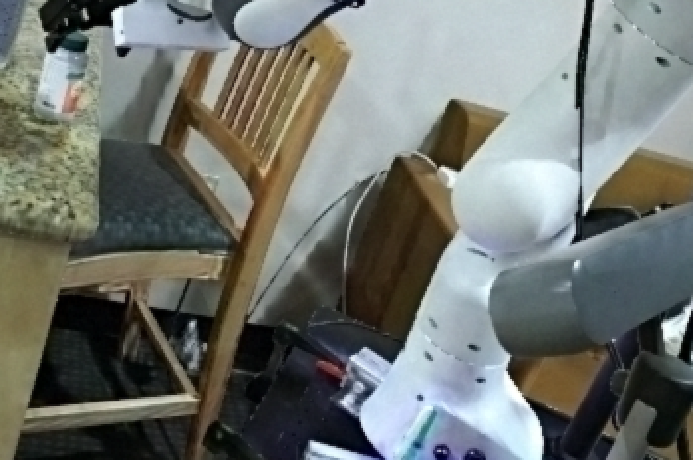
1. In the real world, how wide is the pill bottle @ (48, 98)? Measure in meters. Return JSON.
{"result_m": 0.05}
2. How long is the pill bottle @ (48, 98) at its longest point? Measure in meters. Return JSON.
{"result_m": 0.09}
